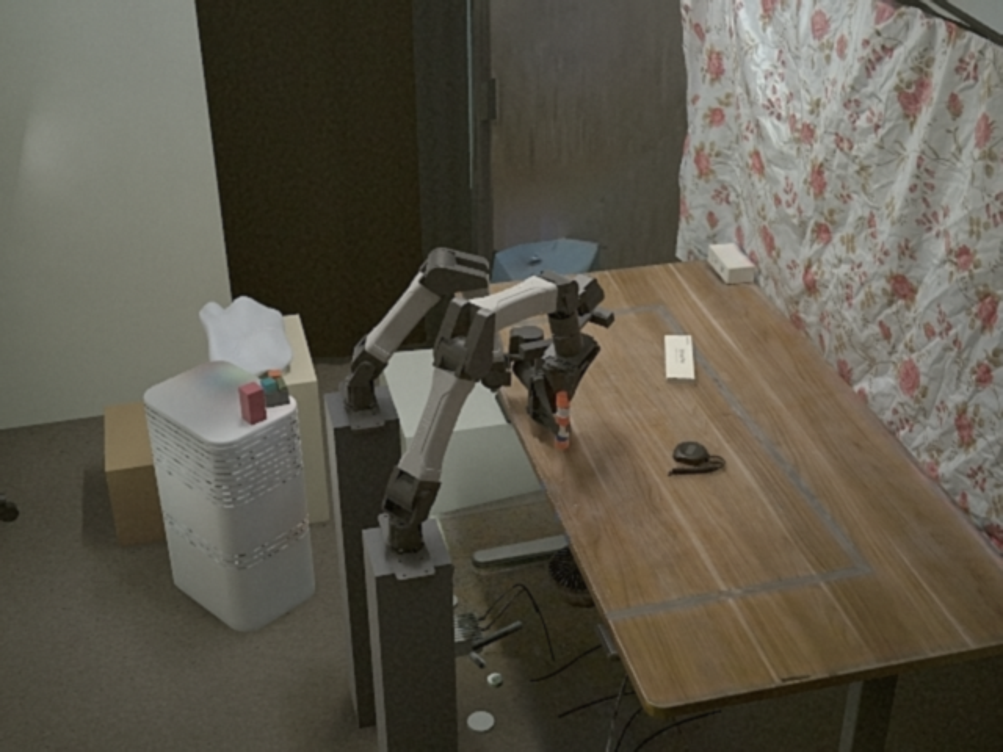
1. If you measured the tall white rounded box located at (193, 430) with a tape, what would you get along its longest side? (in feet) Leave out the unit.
2.3
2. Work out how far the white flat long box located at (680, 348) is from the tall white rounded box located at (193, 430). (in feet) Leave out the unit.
3.9
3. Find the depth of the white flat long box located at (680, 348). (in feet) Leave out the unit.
10.0
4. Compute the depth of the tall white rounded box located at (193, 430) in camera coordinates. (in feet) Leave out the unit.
10.9
